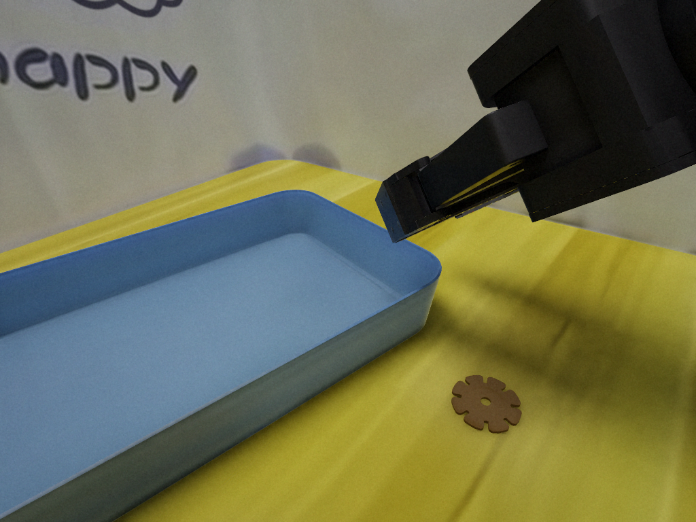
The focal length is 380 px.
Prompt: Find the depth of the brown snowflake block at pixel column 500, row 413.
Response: about 7.1 inches

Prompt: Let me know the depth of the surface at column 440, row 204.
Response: about 5.9 inches

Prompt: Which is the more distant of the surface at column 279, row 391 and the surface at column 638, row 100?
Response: the surface at column 279, row 391

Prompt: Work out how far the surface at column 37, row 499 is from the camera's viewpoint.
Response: about 4.7 inches

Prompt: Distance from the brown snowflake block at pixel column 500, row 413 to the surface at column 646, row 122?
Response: about 5.5 inches

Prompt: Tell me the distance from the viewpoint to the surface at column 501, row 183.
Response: about 5.8 inches

